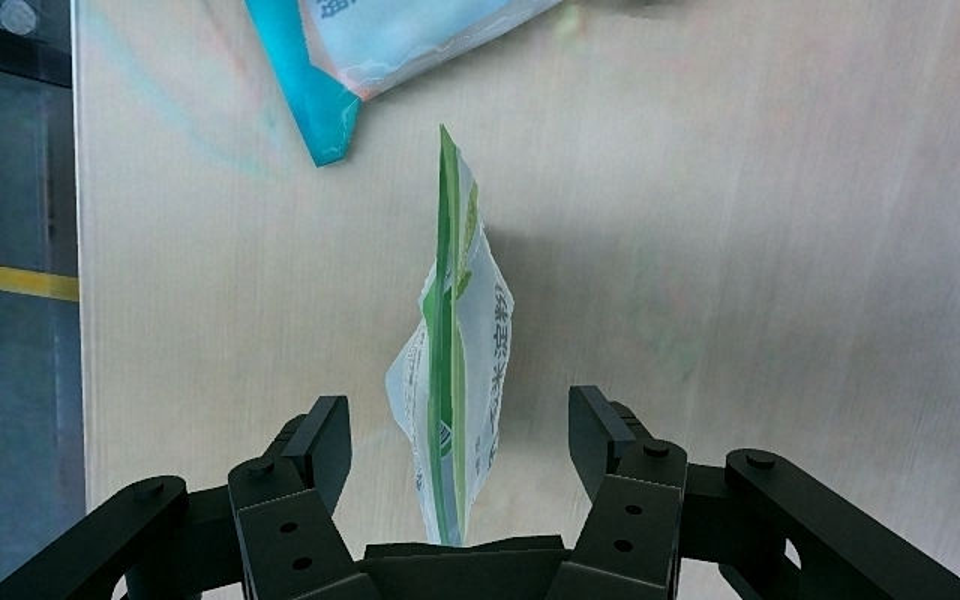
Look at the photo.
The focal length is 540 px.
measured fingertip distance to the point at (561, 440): 7.5 inches
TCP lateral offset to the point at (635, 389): 4.2 inches to the right
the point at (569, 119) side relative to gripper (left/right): right
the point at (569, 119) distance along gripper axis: 6.2 inches
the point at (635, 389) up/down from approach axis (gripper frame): 2.1 inches down
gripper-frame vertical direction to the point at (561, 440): down
